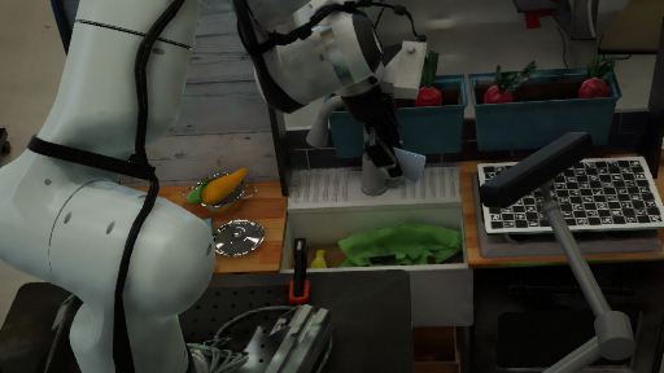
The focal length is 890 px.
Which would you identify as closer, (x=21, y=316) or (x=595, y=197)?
(x=21, y=316)

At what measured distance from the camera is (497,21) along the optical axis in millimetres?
3253

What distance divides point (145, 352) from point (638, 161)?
3.469ft

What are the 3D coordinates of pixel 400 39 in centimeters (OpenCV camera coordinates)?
(24.7, -53.4, 322.4)

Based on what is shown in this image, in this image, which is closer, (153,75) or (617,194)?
(153,75)

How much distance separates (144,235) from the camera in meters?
0.77

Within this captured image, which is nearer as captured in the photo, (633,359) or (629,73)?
(633,359)

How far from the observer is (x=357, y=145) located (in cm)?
165.8

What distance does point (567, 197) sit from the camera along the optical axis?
5.052ft

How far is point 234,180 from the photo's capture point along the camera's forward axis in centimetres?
166.6

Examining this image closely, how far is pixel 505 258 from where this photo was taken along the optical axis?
1.50 metres

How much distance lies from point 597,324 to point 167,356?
483 millimetres

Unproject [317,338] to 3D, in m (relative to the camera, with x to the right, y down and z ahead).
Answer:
(-0.020, 0.200, 1.167)

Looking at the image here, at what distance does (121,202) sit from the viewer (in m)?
0.79

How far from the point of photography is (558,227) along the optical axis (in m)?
1.08

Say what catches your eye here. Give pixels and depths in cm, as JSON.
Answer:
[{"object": "light blue cup", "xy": [418, 162], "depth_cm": 146.0}, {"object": "orange toy vegetable", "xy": [230, 183], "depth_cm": 166.2}, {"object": "silver container", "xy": [231, 203], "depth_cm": 164.6}, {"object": "red radish", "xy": [594, 90], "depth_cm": 158.0}, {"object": "silver pot lid", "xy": [253, 235], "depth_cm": 160.5}]

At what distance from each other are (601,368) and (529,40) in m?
1.67

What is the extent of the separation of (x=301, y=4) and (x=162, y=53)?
316 mm
